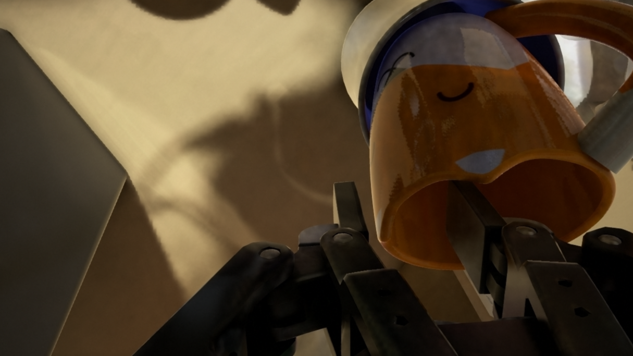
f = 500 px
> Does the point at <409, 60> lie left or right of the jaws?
Compared with the jaws, the point at <409, 60> is off to the right.
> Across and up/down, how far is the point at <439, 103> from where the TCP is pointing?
Pointing the fingers straight at the point at <439, 103> calls for a shift of 15 mm to the right and 32 mm up.
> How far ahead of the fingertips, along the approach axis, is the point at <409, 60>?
Along where the gripper points, the separation between its tips and the point at <409, 60> is 44 mm.
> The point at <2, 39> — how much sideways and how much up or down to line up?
In the plane perpendicular to the gripper's axis, the tool must move to align with the point at <2, 39> by 193 mm to the left and 42 mm up.
